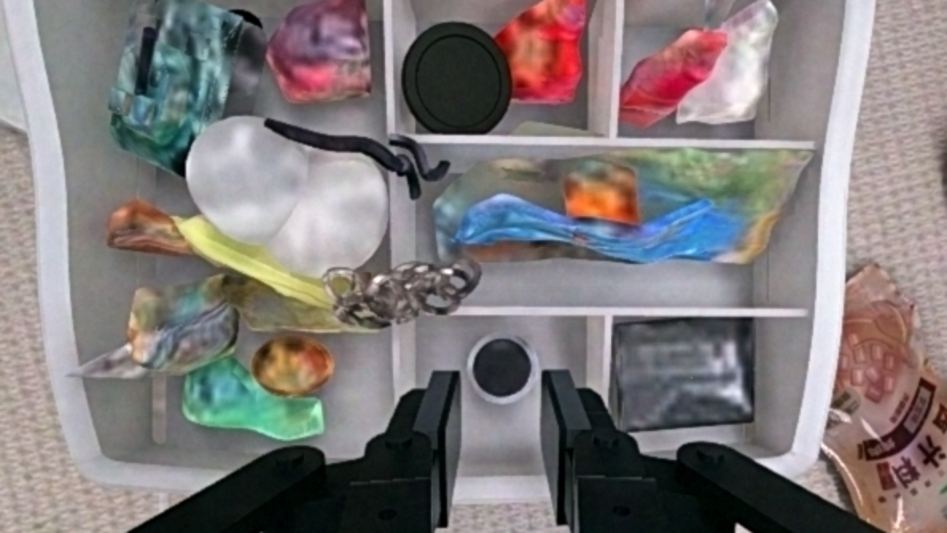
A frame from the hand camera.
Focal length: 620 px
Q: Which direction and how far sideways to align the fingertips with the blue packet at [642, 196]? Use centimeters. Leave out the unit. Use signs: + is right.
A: +4.1
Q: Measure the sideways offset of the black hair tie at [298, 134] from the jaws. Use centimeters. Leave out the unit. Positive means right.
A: -4.7
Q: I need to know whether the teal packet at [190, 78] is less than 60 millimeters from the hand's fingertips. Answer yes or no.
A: no
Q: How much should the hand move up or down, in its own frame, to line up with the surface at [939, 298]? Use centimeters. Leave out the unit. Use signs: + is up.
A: -3.3
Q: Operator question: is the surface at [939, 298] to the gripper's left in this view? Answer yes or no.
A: no
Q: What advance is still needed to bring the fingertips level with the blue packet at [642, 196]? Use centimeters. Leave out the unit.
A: 3.5
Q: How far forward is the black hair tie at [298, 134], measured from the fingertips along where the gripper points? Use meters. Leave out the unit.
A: 0.011
